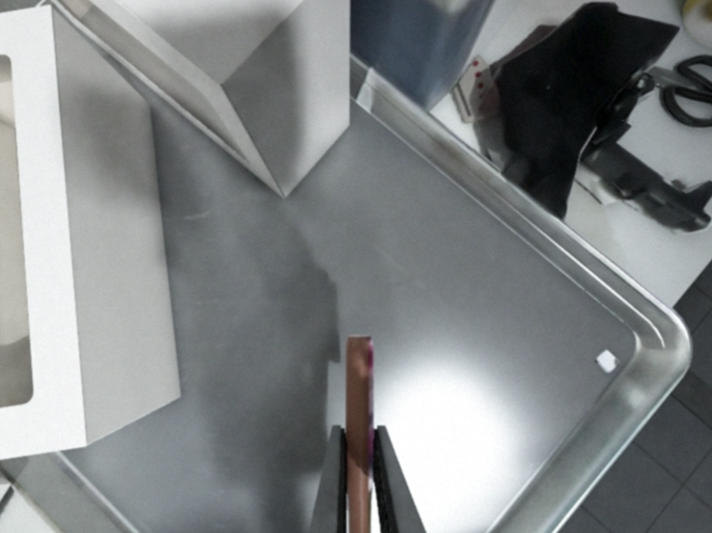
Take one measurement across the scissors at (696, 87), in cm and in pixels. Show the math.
Actual size ≈ 6.3 cm
Opposite edges: (689, 58), (706, 127)
Apparent size = √((706 − 689)² + (127 − 58)²) = 71 px
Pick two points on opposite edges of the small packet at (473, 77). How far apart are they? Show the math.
Actual size ≈ 5.6 cm
Opposite edges: (461, 116), (480, 56)
Apparent size = √((480 − 461)² + (116 − 56)²) = 63 px
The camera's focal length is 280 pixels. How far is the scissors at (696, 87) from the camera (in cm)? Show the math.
Depth = focal length × actual size / apparent size = 280 × 6.3 / 71 = 24.8 cm
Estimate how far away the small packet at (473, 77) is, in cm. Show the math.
Depth = focal length × actual size / apparent size = 280 × 5.6 / 63 = 24.9 cm
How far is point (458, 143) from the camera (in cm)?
21.7
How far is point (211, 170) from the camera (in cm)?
24.1
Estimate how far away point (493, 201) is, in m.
0.226
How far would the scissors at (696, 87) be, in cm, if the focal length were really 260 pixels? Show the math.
Depth = focal length × actual size / apparent size = 260 × 6.3 / 71 = 23.1 cm
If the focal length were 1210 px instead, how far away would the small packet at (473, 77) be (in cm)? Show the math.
Depth = focal length × actual size / apparent size = 1210 × 5.6 / 63 = 107.6 cm
